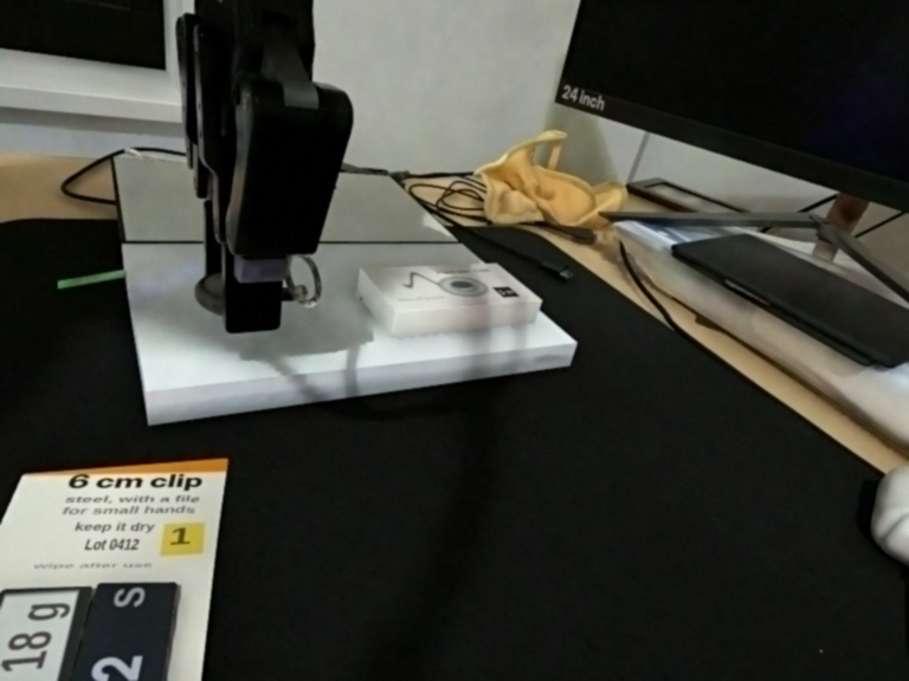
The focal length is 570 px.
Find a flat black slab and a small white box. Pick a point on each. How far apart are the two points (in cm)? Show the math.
Flat black slab: pixel (861, 322), depth ~ 37.7 cm
Small white box: pixel (416, 312), depth ~ 28.6 cm
Gap across the image ~ 28.6 cm
Depth gap = 37.7 - 28.6 = 9.1 cm
Straight-line distance = sqrt(gap across the image**2 + depth gap**2) = sqrt(28.6**2 + 9.1**2) = 30.0 cm
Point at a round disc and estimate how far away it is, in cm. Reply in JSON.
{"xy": [289, 294], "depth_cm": 24.8}
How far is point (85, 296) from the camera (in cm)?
29.1
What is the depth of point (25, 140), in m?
0.554
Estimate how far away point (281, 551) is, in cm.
19.1
